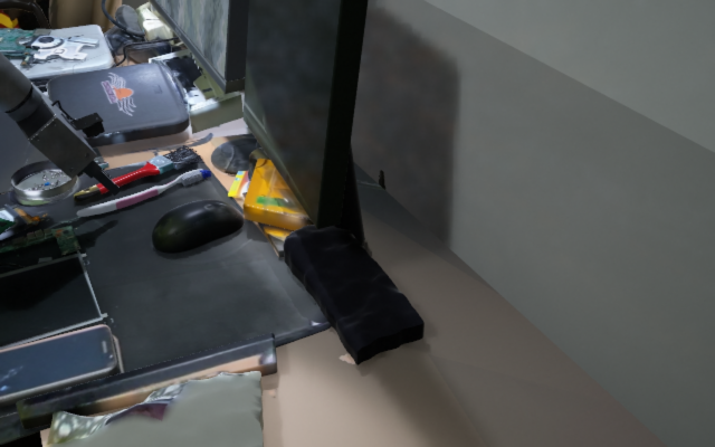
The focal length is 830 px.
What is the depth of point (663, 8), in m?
0.640
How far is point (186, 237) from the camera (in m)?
1.048
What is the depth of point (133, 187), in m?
1.197
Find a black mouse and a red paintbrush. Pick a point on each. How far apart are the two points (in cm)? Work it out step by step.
Black mouse: pixel (180, 226), depth ~ 104.8 cm
Red paintbrush: pixel (159, 165), depth ~ 121.1 cm
Offset in the image plane ~ 11.0 cm
Depth offset = 121.1 - 104.8 = 16.3 cm
Distance = sqrt(offset in the image plane**2 + depth offset**2) = sqrt(11.0**2 + 16.3**2) = 19.7 cm
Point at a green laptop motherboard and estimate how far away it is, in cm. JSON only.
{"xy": [16, 48], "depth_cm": 154.0}
